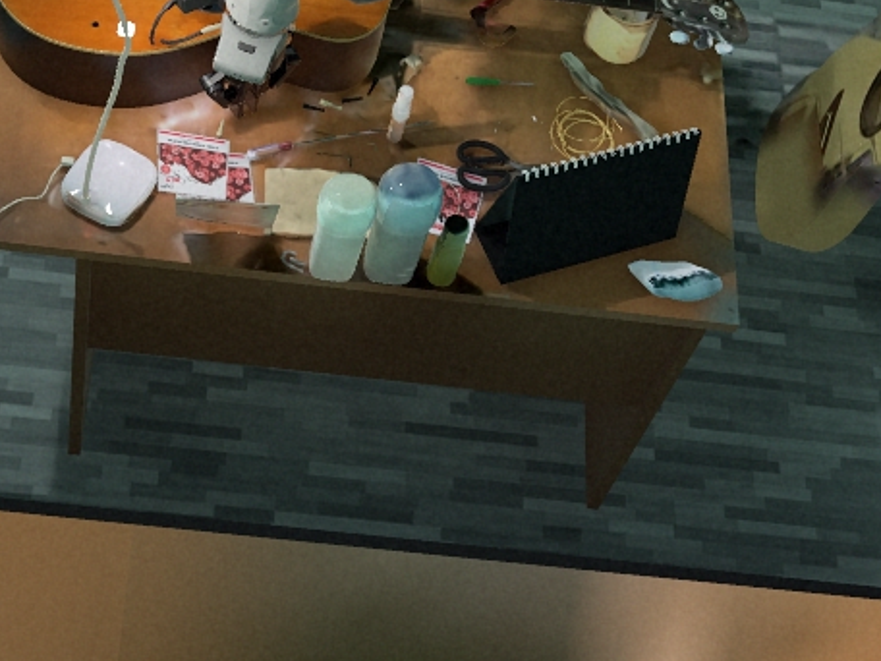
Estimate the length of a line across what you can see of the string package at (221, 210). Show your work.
Real size ≈ 12.3 cm
Opposite edges: (175, 205), (276, 217)
Size in the image = √((276 − 175)² + (217 − 205)²) = 102 px
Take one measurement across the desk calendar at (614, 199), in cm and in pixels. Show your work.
Real size ≈ 27.5 cm
Opposite edges: (477, 237), (689, 179)
Size in the image = √((689 − 477)² + (237 − 179)²) = 220 px
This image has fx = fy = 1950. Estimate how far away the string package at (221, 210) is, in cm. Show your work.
Distance = focal length × real size ÷ size in the image = 1950 × 12.3 ÷ 102 = 235.1 cm
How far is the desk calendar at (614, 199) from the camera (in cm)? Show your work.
Distance = focal length × real size ÷ size in the image = 1950 × 27.5 ÷ 220 = 243.8 cm
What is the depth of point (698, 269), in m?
2.45
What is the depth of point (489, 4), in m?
2.65
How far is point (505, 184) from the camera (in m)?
2.50
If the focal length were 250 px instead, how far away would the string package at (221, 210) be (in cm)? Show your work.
Distance = focal length × real size ÷ size in the image = 250 × 12.3 ÷ 102 = 30.1 cm
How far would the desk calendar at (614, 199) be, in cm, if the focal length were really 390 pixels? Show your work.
Distance = focal length × real size ÷ size in the image = 390 × 27.5 ÷ 220 = 48.8 cm
